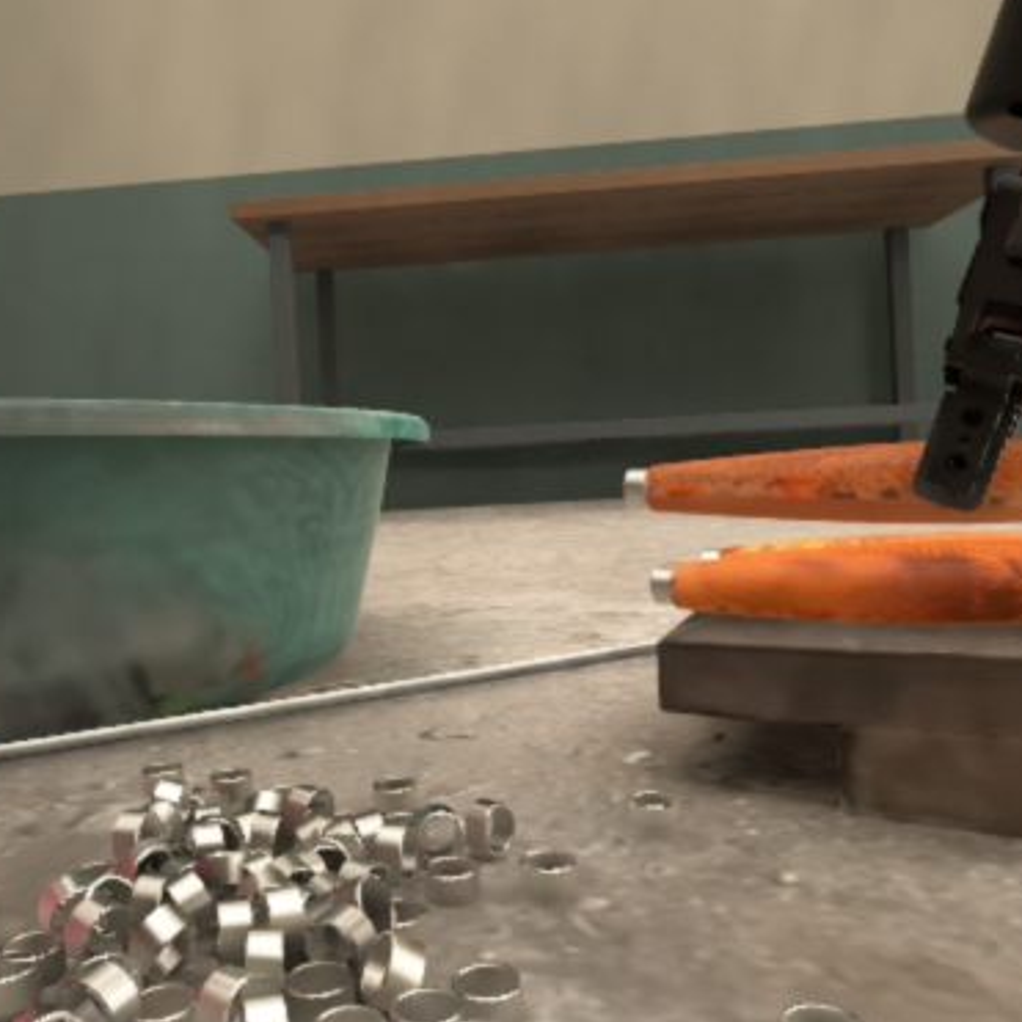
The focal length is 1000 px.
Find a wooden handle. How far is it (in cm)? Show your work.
Location: (778, 483)
Edge pixels: (888, 443), (888, 523)
Span in pixels = 523 − 443 = 80 px
Physical span ≈ 2.9 cm
Distance from the camera = focal length × physical span / span in pixels = 1000 × 2.9 / 80 = 36.2 cm
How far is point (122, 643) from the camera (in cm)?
52.1
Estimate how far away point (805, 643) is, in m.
0.38
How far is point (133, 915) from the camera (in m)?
0.29
